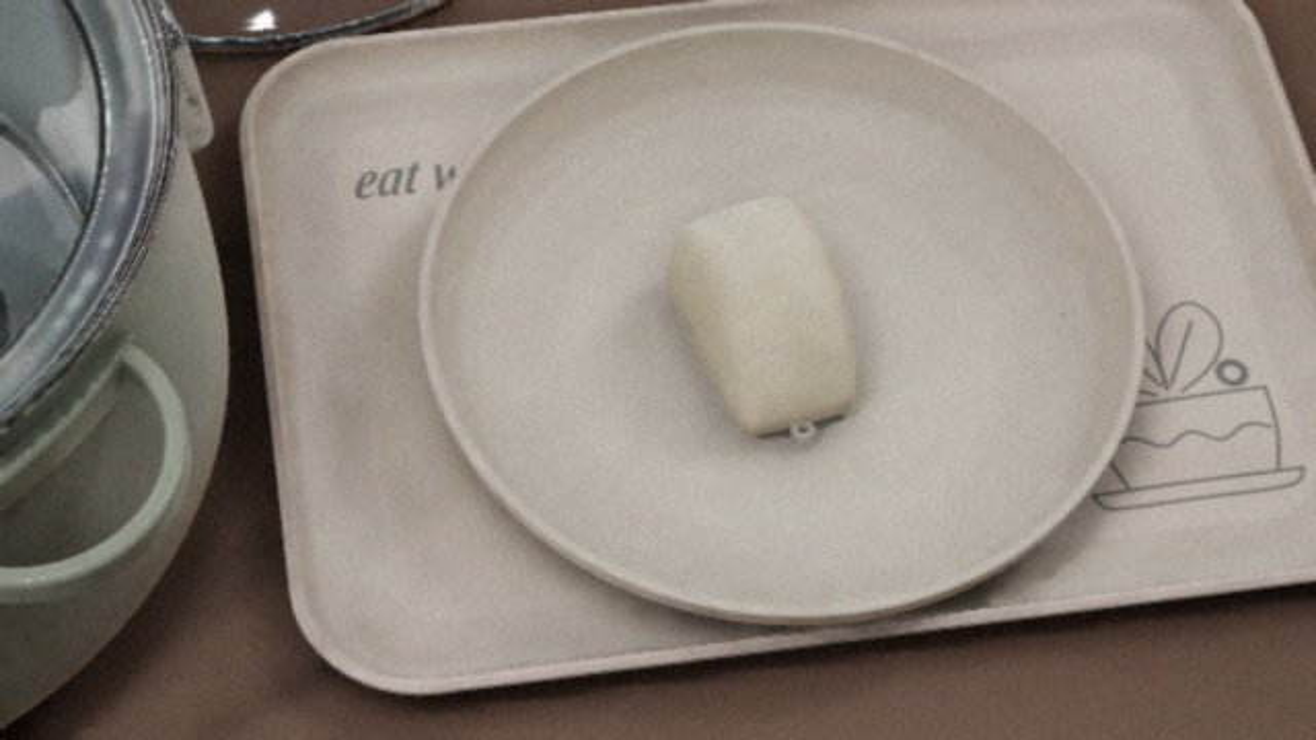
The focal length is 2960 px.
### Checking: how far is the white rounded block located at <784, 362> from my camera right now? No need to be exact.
31in

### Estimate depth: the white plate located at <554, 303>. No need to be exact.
33in

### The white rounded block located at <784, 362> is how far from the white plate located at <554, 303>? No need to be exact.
3in

